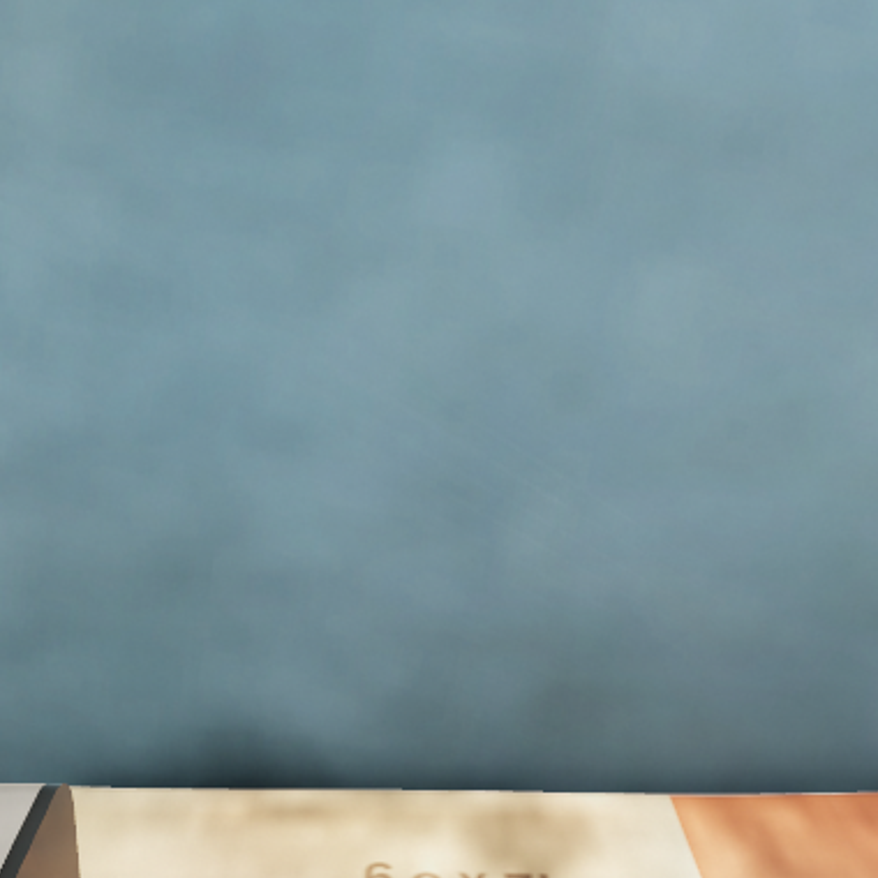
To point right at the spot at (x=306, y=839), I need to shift 24 mm to the left and 23 mm down.
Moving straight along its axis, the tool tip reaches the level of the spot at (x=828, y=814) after 31 mm.
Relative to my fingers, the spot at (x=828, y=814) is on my right.
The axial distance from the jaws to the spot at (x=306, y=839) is 25 mm.
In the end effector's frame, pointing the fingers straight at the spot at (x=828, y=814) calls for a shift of 47 mm to the right and 24 mm down.
